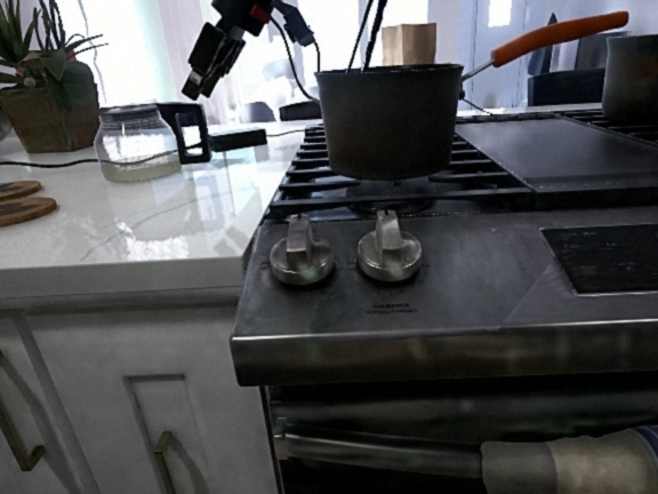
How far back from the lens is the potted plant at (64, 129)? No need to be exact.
The potted plant at (64, 129) appears at a camera distance of 93 centimeters.
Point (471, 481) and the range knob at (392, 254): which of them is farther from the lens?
Of the two, point (471, 481) and the range knob at (392, 254), the farther is point (471, 481).
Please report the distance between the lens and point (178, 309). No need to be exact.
The depth of point (178, 309) is 42 centimeters.
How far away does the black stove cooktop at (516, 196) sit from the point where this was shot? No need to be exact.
Seen from the camera, the black stove cooktop at (516, 196) lies at a depth of 40 centimeters.
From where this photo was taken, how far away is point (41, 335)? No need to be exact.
The distance between the camera and point (41, 335) comes out to 44 centimeters.
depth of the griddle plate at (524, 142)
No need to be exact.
The griddle plate at (524, 142) lies at roughly 61 centimeters from the camera.
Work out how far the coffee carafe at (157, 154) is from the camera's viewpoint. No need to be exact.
From where the picture was taken, the coffee carafe at (157, 154) is about 65 centimeters away.
